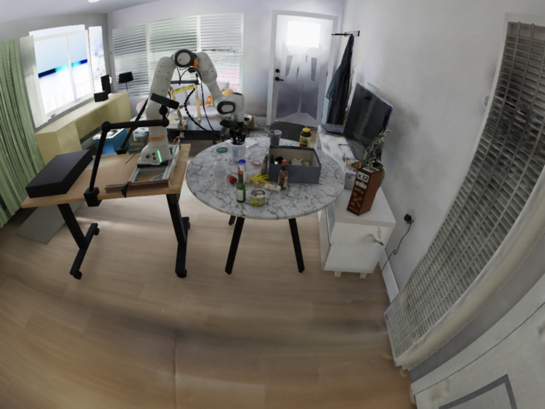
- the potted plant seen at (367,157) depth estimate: 147 cm.
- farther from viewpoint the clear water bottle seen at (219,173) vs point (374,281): Point (374,281).
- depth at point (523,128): 49 cm.
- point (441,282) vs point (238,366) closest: Point (441,282).
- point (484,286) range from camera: 68 cm.
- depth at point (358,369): 126 cm.
